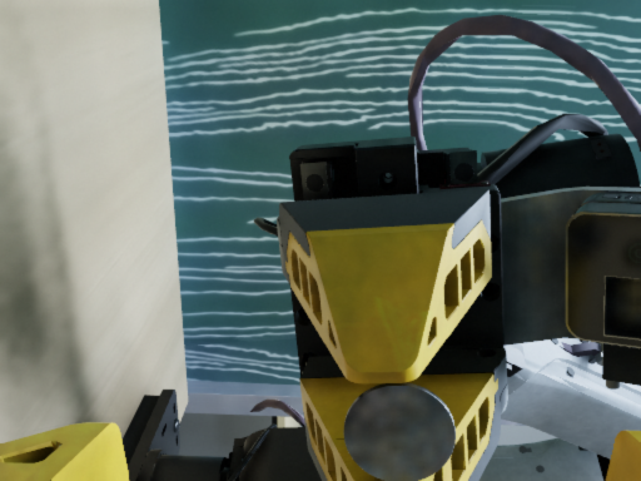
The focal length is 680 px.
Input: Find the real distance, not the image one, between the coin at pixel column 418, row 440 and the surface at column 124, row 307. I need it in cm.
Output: 43.5 cm
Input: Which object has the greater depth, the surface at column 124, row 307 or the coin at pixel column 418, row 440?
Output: The surface at column 124, row 307
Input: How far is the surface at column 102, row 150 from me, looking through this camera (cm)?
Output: 48.7 cm
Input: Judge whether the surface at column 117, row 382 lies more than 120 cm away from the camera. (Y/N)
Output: N
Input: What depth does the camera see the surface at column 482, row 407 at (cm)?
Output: 19.9 cm
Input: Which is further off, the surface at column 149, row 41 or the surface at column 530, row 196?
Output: The surface at column 149, row 41
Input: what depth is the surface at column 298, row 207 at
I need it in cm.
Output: 19.0 cm
